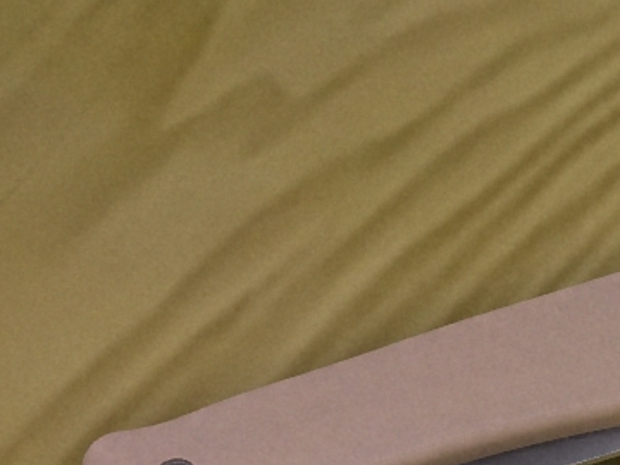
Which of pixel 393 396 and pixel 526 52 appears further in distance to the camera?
pixel 526 52

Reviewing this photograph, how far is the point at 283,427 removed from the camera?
0.923 feet

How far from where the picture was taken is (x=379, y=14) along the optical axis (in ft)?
1.134

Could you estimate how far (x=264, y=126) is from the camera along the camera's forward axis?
331 mm

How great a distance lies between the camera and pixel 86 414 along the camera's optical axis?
0.298 metres

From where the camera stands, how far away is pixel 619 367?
28.4 centimetres

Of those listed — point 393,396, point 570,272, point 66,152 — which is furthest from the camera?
point 66,152

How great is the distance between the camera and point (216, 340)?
305 millimetres

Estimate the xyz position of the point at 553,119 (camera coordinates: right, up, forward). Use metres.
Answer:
(0.038, 0.018, 0.329)

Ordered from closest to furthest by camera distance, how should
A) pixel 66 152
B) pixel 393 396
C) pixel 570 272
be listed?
pixel 393 396
pixel 570 272
pixel 66 152

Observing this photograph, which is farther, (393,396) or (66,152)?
(66,152)

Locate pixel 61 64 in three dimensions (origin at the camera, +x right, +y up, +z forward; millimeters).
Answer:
(-41, 27, 343)

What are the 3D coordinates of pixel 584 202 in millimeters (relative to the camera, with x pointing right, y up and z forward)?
(41, 5, 317)

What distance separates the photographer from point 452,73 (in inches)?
13.24

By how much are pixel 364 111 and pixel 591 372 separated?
68mm

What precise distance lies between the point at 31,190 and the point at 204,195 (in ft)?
0.088

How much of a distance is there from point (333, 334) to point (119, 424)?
33 mm

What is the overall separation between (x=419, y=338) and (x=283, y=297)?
0.091ft

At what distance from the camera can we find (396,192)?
1.053 ft

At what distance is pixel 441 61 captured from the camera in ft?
1.109
